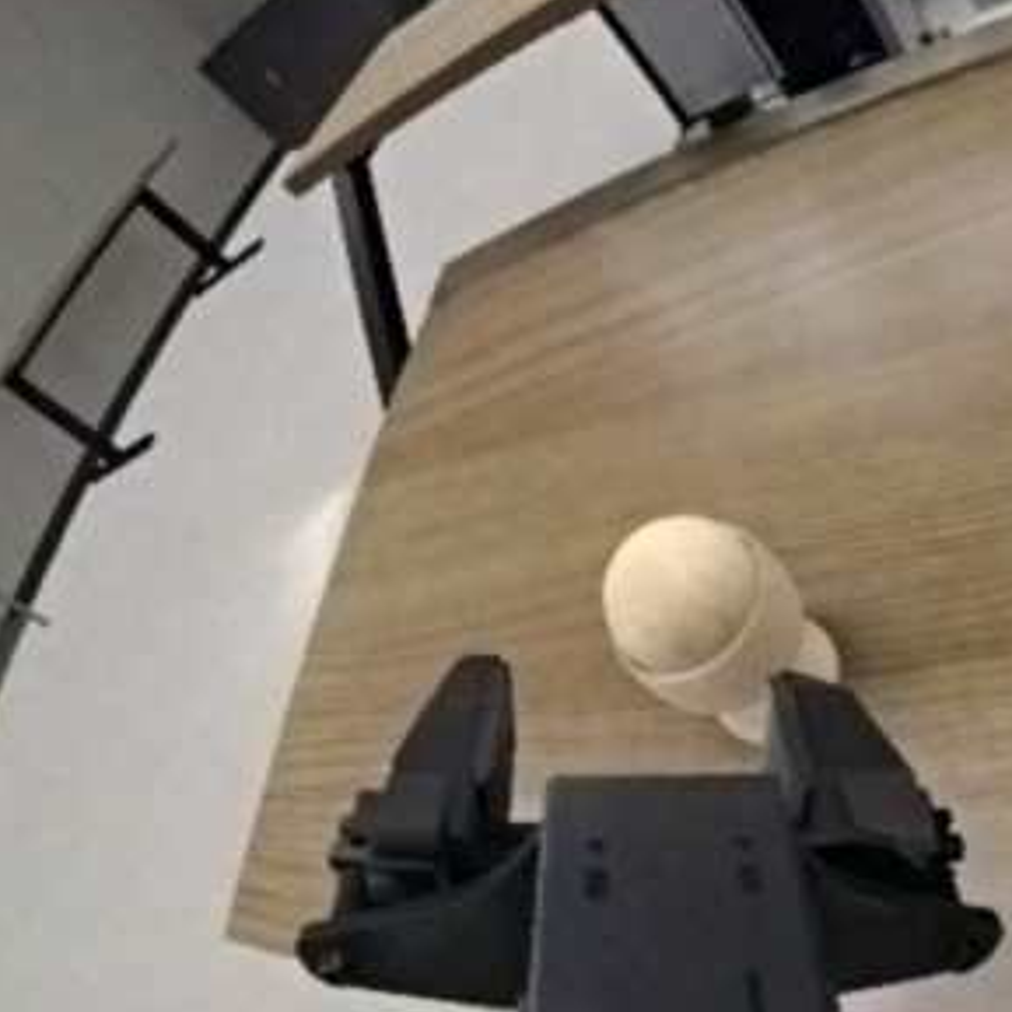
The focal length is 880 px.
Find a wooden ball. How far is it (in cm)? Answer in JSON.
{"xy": [702, 597], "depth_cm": 20.5}
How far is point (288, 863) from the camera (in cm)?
35.0
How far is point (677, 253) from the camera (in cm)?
42.6
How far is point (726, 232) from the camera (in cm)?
41.1
